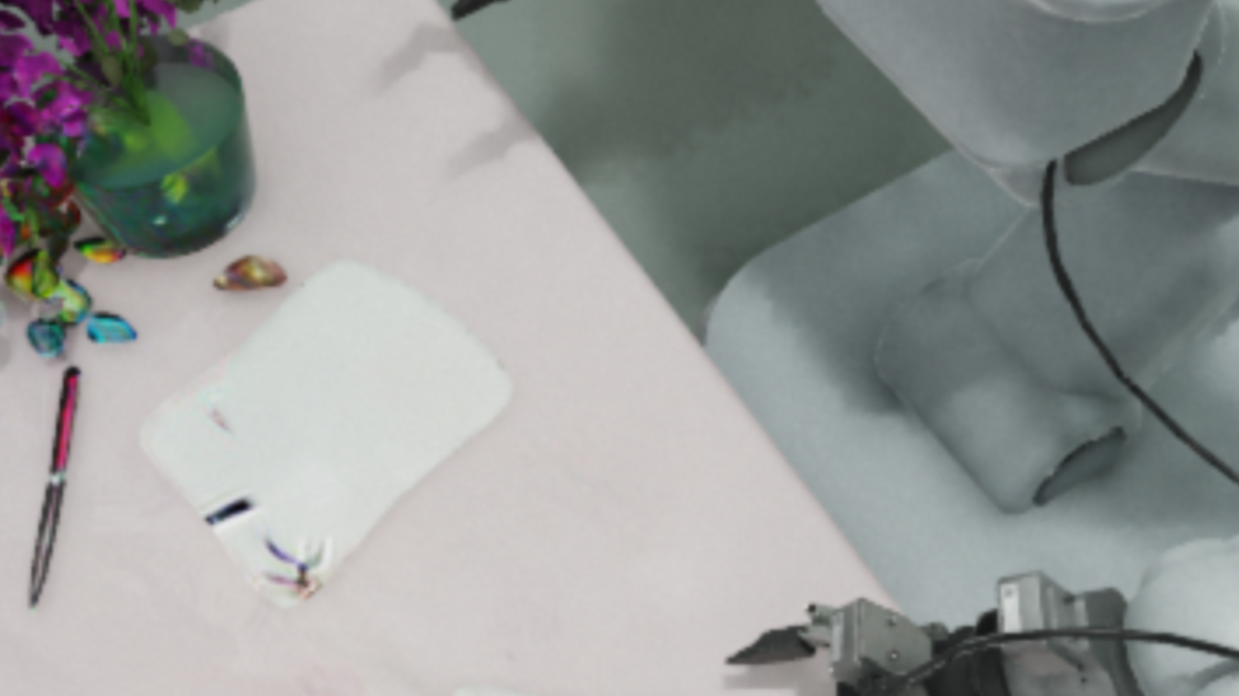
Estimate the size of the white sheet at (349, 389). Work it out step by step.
Real size ≈ 24.4 cm
Opposite edges: (210, 525), (437, 303)
Size in pixels = √((437 − 210)² + (525 − 303)²) = 318 px
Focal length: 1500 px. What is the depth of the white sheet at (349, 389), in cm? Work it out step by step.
Distance from the camera = focal length × real size ÷ size in pixels = 1500 × 24.4 ÷ 318 = 115.1 cm
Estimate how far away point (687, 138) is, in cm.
194.7
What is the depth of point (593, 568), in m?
1.052
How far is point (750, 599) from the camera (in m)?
1.030
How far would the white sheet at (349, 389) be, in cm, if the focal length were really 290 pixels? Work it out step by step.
Distance from the camera = focal length × real size ÷ size in pixels = 290 × 24.4 ÷ 318 = 22.3 cm
